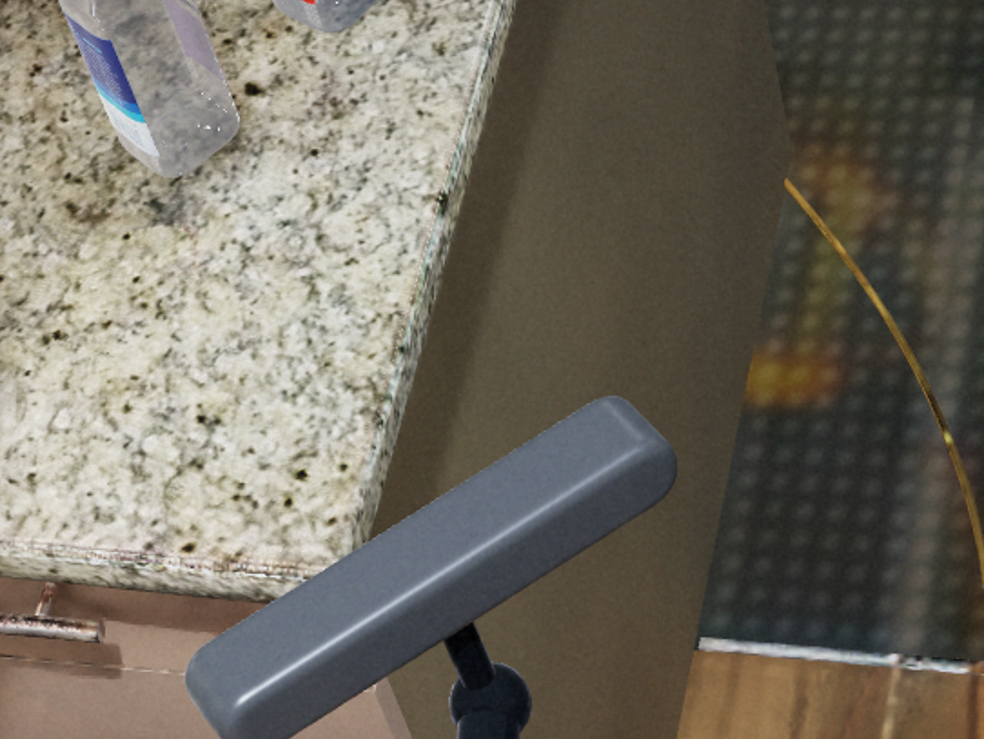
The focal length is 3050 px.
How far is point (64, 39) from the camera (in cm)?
181.7
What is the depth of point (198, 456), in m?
1.590
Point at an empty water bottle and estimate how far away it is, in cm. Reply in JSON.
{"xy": [131, 26], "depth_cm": 162.8}
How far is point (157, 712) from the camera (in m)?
1.755
